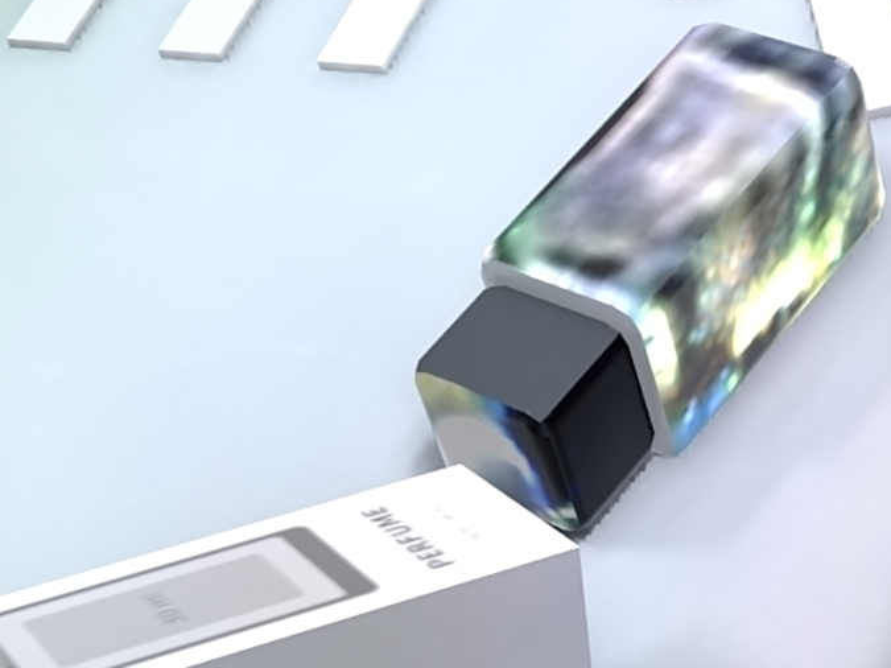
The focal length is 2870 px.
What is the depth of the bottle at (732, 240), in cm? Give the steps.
True span ≈ 5.0 cm
Endpoints: (604, 121), (804, 307)
Span in the image = √((804 - 604)² + (307 - 121)²) = 273 px
Depth = focal length · true span / span in the image = 2870 · 5.0 / 273 = 52.6 cm
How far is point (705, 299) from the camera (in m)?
0.50
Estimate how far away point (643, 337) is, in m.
0.49
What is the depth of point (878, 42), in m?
0.57
